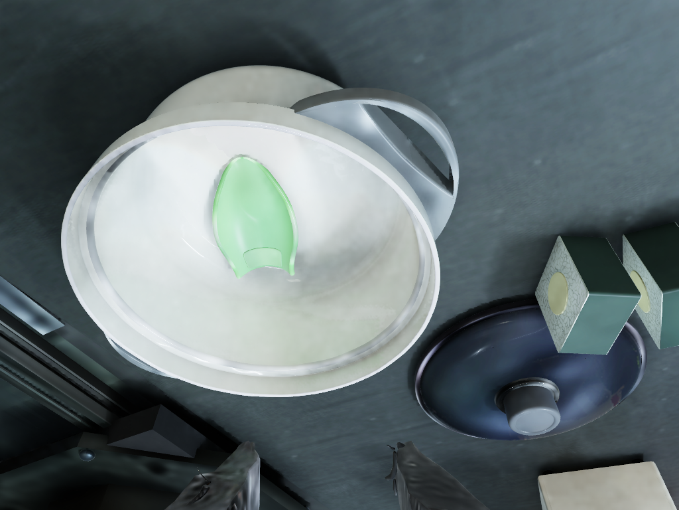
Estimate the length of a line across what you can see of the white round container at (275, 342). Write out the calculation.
Actual span: about 11.3 cm
Edges: (71, 195), (439, 264)
Apparent span = sqrt((439 - 71)^2 + (264 - 195)^2) = 374 px
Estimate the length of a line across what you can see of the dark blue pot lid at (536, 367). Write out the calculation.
Actual span: about 12.0 cm
Edges: (415, 392), (645, 346)
Apparent span = sqrt((645 - 415)^2 + (392 - 346)^2) = 235 px
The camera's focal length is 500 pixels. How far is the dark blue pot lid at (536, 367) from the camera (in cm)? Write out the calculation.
Depth = focal length * actual span / apparent span = 500 * 12.0 / 235 = 25.5 cm
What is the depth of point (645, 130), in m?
0.186
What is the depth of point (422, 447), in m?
0.336
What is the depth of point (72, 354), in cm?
28.1
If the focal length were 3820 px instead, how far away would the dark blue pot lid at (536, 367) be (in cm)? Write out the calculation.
Depth = focal length * actual span / apparent span = 3820 * 12.0 / 235 = 195.1 cm
